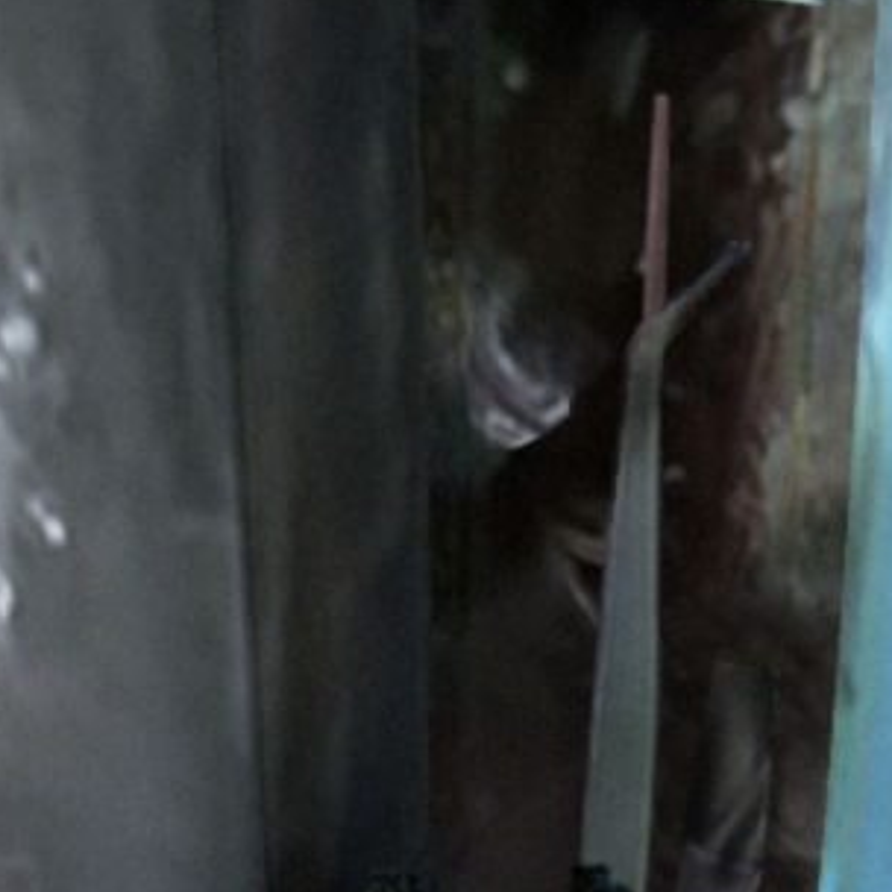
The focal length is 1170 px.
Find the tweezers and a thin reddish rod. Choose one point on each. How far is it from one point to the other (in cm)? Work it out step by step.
Tweezers: pixel (626, 632), depth ≈ 15.0 cm
Thin reddish rod: pixel (655, 189), depth ≈ 14.1 cm
Offset in the image plane ≈ 5.4 cm
Depth offset = 15.0 - 14.1 = 0.9 cm
Total distance = sqrt(offset in the image plane^2 + depth offset^2) = sqrt(5.4^2 + 0.9^2) = 5.5 cm
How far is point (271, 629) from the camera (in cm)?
8.4
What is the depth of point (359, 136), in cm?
8.8
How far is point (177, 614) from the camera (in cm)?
8.4
